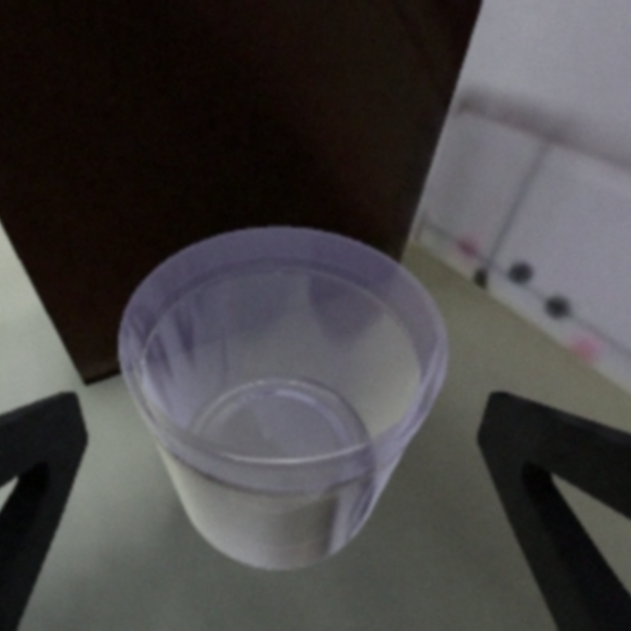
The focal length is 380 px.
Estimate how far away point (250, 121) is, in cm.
13.5
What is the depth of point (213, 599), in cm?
12.1
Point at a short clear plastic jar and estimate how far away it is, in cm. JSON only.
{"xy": [279, 384], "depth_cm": 8.0}
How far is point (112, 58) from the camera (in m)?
0.11
